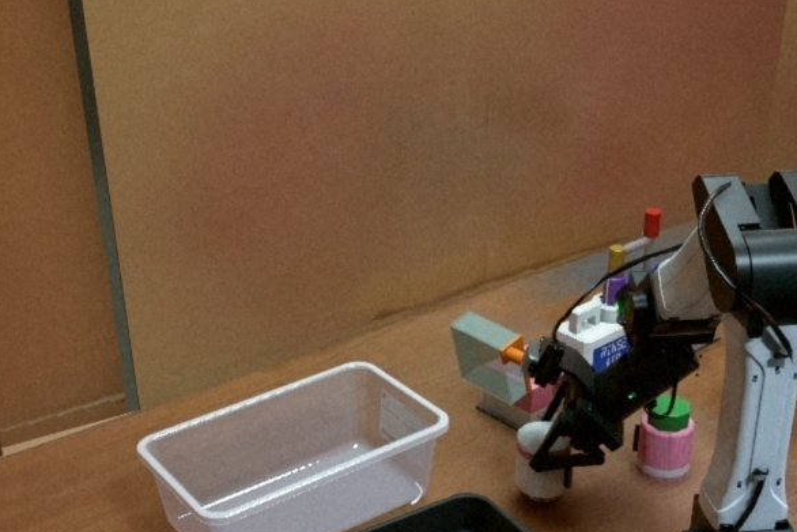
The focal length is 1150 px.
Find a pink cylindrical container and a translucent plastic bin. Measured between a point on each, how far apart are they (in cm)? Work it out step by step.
Pink cylindrical container: pixel (673, 452), depth ~ 132.0 cm
Translucent plastic bin: pixel (346, 431), depth ~ 141.6 cm
Offset across the image ~ 37.5 cm
Depth offset = 141.6 - 132.0 = 9.6 cm
Distance = sqrt(offset across the image**2 + depth offset**2) = sqrt(37.5**2 + 9.6**2) = 38.7 cm
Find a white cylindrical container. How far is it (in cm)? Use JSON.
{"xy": [536, 486], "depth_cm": 127.8}
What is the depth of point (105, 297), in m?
1.47
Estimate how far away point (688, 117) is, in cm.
190.3
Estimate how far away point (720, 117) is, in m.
1.95
